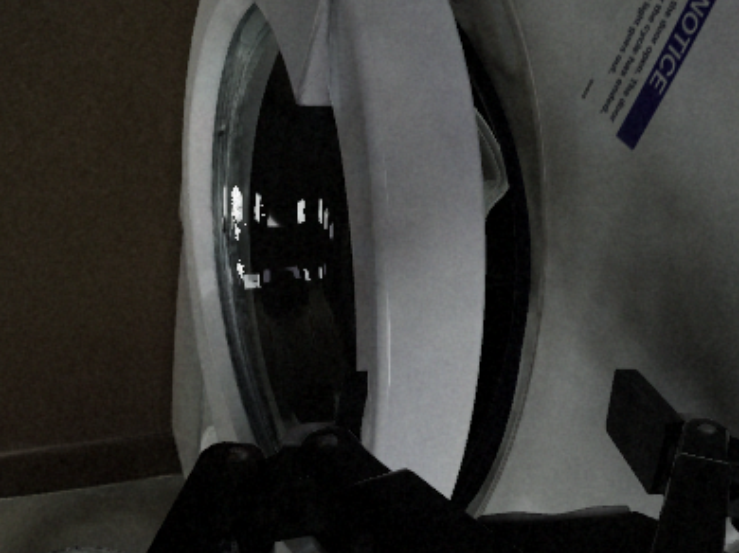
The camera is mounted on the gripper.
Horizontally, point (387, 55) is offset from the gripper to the left.
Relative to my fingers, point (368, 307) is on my left.
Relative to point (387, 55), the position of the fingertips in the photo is lower.
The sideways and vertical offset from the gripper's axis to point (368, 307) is 3.7 centimetres left and 1.6 centimetres up.
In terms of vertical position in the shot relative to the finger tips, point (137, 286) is further up.
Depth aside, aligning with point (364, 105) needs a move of 3.8 centimetres left and 8.4 centimetres up.
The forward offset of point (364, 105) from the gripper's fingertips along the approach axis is 3.0 centimetres.
